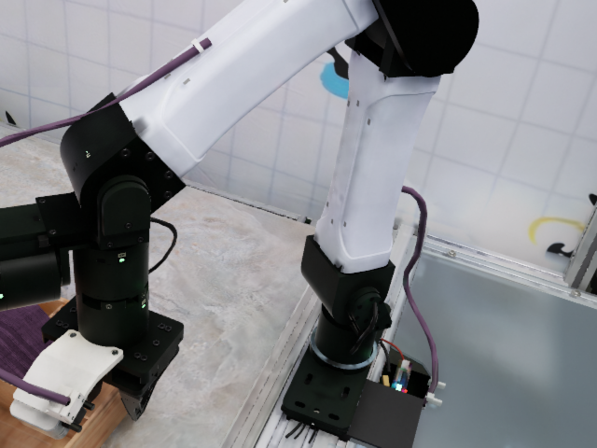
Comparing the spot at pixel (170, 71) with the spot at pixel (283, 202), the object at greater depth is the spot at pixel (283, 202).
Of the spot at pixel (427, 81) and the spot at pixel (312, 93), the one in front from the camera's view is the spot at pixel (427, 81).
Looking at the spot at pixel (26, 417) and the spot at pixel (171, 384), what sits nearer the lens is the spot at pixel (26, 417).
